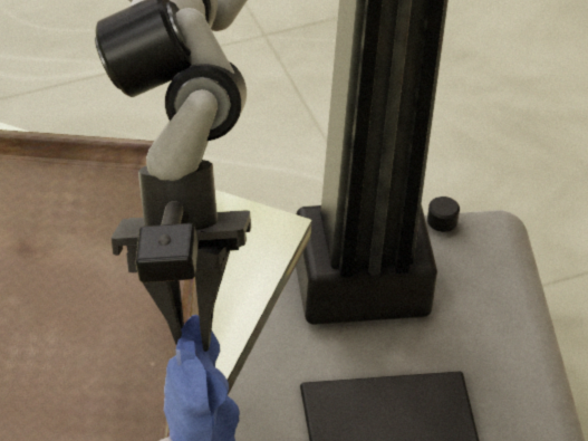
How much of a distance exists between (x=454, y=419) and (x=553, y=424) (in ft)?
0.39

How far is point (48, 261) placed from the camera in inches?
87.44

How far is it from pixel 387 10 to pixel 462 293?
519 millimetres

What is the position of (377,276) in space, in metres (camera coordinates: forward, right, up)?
(2.847, 0.101, -0.067)

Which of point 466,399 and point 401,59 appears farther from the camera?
point 466,399

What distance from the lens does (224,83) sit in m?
1.76

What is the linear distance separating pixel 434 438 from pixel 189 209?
1.05 metres

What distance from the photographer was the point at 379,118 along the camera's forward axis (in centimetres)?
266.9

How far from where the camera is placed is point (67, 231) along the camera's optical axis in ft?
7.38

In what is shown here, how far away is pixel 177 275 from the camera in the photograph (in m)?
1.72

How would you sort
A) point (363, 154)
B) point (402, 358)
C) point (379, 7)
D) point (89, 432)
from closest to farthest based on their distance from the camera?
point (89, 432) < point (379, 7) < point (363, 154) < point (402, 358)

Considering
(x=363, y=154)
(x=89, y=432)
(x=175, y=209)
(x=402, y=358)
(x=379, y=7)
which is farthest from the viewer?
(x=402, y=358)

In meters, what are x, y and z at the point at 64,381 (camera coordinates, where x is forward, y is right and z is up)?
(2.122, -0.207, -0.145)

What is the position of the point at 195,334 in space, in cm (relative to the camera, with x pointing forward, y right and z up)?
(184.2, -7.7, -8.9)

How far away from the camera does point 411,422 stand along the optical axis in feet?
9.15

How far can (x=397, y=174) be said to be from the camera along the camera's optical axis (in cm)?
273.9

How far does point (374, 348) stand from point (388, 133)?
1.079 feet

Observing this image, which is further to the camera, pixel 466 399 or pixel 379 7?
pixel 466 399

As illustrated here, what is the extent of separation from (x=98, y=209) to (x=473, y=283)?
0.81 meters

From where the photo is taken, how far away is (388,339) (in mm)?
2885

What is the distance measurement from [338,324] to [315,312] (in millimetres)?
40

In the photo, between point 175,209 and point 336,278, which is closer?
point 175,209

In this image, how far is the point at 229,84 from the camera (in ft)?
5.78
